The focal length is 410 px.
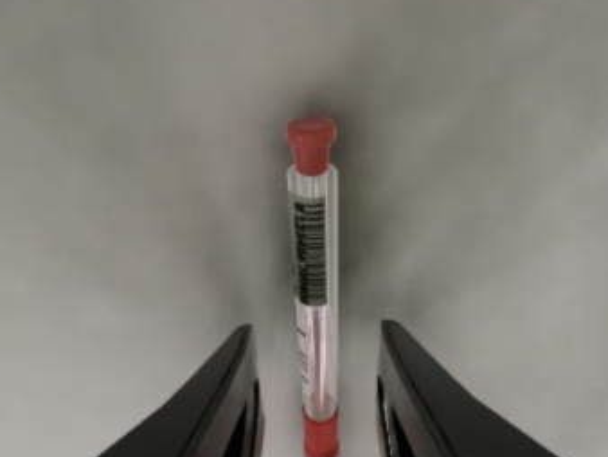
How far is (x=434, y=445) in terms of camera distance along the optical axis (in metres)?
0.052

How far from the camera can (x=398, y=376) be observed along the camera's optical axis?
0.230ft

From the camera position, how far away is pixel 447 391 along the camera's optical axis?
6.4cm

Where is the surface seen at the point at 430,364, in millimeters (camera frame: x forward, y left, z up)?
(73, -23, -25)

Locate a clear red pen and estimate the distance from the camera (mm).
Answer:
(310, 184), 72 mm

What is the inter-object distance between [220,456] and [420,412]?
3.1cm

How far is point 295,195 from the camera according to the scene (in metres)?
0.075

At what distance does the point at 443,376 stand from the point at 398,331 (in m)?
0.020

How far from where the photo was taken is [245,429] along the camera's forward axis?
0.285 ft

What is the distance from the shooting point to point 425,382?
6.7cm

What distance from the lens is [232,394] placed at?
7.1cm

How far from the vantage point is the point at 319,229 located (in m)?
0.077

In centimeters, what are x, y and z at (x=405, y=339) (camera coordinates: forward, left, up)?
(8.5, -2.2, -2.4)

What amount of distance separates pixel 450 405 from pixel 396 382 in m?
0.013
